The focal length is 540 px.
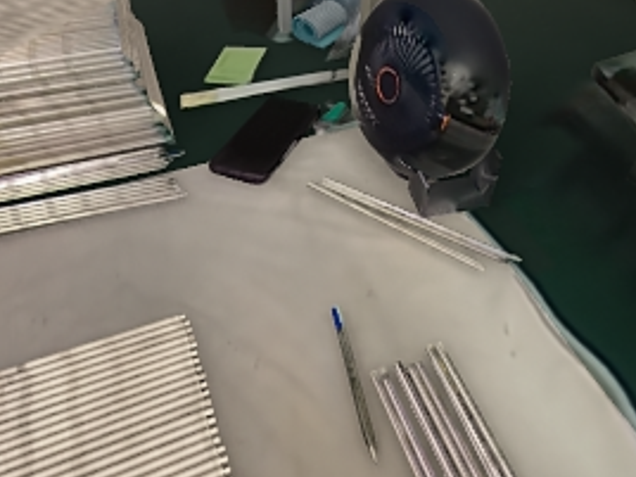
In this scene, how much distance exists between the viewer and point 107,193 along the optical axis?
63.6 cm

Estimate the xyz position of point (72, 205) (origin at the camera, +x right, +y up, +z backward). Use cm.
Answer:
(-27.1, 4.8, -62.5)

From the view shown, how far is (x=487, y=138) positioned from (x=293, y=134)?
269mm

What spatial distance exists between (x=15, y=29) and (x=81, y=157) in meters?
0.167

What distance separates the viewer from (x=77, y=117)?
63.2cm

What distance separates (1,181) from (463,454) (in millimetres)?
571

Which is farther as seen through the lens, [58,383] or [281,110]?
[281,110]

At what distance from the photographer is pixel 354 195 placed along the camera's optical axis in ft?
2.071

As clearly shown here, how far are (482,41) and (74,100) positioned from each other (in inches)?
18.01

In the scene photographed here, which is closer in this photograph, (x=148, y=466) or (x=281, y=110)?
(x=148, y=466)

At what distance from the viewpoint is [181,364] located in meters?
0.501

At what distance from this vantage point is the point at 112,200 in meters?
0.629

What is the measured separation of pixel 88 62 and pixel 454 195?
0.444 m

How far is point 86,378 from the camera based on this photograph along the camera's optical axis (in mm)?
495

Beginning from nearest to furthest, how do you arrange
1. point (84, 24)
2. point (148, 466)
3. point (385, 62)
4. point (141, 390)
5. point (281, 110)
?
point (148, 466)
point (141, 390)
point (385, 62)
point (84, 24)
point (281, 110)

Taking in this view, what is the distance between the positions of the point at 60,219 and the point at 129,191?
0.248ft

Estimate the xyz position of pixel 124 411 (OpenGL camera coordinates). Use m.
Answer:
(-0.152, -0.128, -0.477)

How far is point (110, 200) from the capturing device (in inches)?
24.86

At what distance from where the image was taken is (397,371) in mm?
495

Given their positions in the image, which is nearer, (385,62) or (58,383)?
(58,383)

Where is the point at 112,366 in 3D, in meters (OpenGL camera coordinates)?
(-0.173, -0.099, -0.503)

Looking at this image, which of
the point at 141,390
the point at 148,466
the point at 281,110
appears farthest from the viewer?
the point at 281,110

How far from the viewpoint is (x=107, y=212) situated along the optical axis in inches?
24.55
